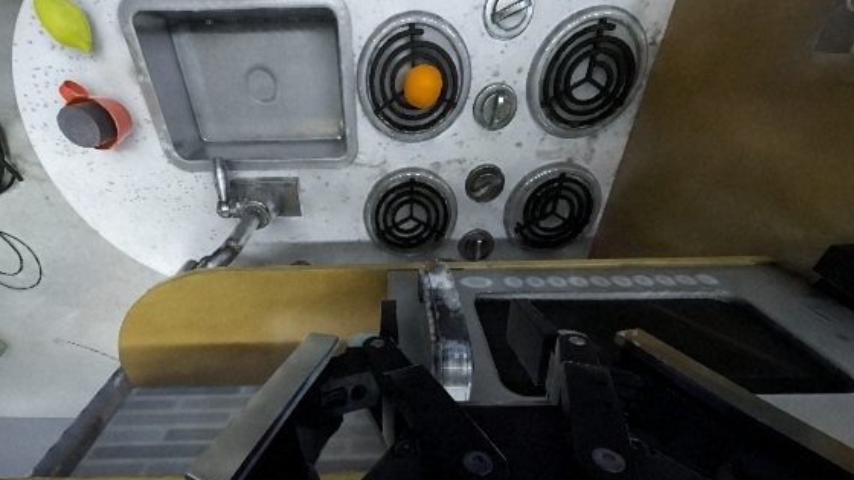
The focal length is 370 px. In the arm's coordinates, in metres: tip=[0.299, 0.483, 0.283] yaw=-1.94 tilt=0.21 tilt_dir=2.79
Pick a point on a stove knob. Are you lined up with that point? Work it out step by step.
Stove knob: pixel (504, 14)
Spot straight below the gripper: (407, 139)
Error right in the image ≈ 0.099 m
Error up in the image ≈ 0.125 m
Image right, in the arm's axes = (cos(yaw), sin(yaw)) = (cos(-1.94), sin(-1.94)) = (-0.361, -0.933)
Image up, in the arm's axes = (-sin(yaw), cos(yaw)) = (0.933, -0.361)
Move = error right × image right + error up × image up = 0.099 × (-0.361, -0.933) + 0.125 × (0.933, -0.361) = (0.081, -0.137) m
New position = tip + move = (0.299, 0.483) + (0.081, -0.137) = (0.380, 0.346) m
Distance to move = √(0.081² + (-0.137)²) = 0.159 m
Lined up (within 0.02 m)? 0.159 ≥ 0.02, so no
